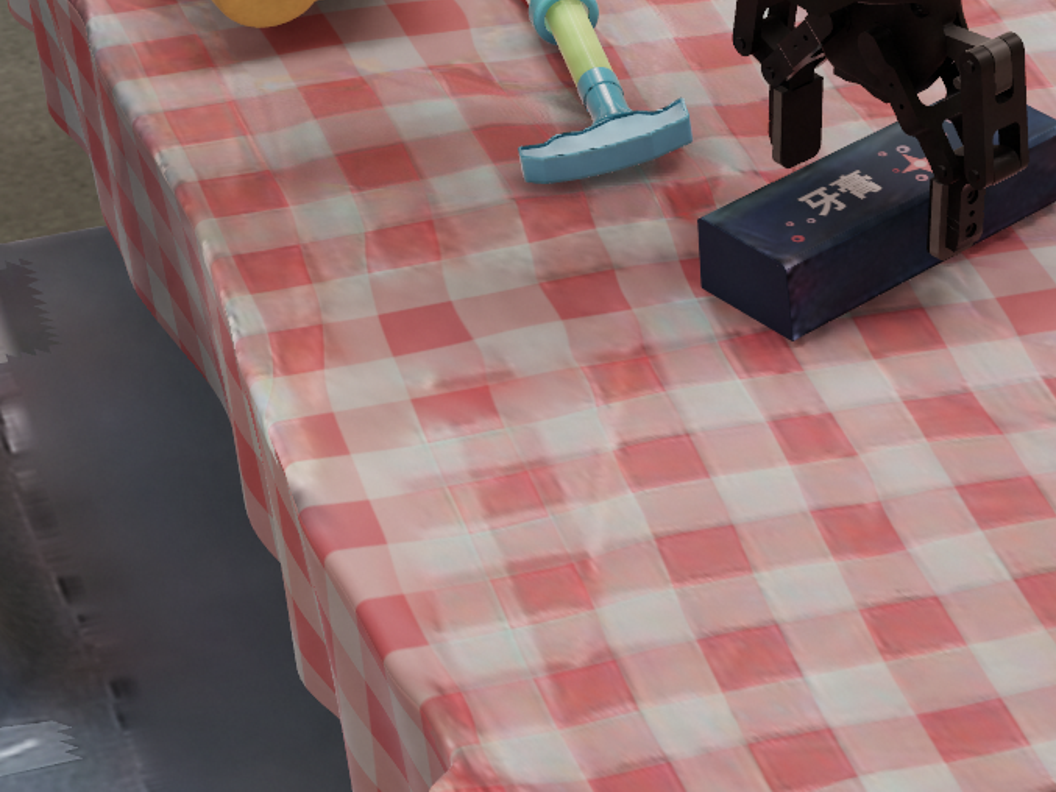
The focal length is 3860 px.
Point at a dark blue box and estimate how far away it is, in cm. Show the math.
Position in the image: (869, 194)
Edges: (789, 173), (856, 306)
Size in pixels = √((856 - 789)² + (306 - 173)²) = 149 px
Actual size ≈ 6.4 cm
Depth = focal length · actual size / size in pixels = 3860 · 6.4 / 149 = 165.8 cm
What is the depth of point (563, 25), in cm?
170.9
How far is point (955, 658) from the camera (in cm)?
138.2
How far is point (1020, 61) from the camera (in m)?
1.50
